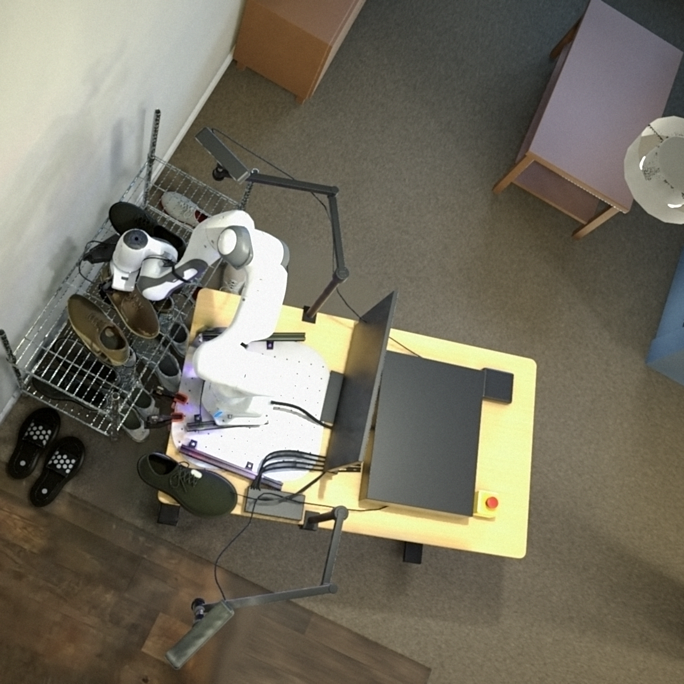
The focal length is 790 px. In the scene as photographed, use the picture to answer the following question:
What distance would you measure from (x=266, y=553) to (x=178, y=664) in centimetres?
147.8

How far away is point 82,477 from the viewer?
3.11 meters

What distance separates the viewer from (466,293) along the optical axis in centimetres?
381.7

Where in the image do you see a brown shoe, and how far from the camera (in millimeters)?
[87,316], 2626 millimeters

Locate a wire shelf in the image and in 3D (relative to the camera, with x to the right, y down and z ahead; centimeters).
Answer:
(5, 344), at (-101.7, 0.7, 240.2)

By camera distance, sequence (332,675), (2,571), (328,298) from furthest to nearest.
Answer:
(328,298) → (332,675) → (2,571)

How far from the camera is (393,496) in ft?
8.01

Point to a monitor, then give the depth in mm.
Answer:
(358,388), 2372 mm

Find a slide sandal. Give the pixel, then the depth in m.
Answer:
(28,458), 3.058 m

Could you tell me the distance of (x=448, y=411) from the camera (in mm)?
2567

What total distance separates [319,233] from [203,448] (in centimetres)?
155.1

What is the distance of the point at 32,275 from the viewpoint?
2490mm

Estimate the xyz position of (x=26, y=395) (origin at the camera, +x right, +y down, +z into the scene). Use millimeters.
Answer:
(-1237, 208, 3112)

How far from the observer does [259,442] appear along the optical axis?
2.46m

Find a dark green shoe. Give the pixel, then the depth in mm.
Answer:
[168,475], 2279 mm

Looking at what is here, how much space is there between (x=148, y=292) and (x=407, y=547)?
1.65 metres

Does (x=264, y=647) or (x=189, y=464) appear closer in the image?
(x=189, y=464)

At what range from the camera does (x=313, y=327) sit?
2616 millimetres

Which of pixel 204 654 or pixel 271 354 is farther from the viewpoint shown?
pixel 204 654

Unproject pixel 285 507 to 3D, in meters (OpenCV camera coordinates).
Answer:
(-0.170, 0.500, 2.401)

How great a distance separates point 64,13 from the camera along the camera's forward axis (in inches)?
66.68

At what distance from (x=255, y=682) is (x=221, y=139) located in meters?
2.35

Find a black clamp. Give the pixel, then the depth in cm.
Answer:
(154, 420), 237.0 cm
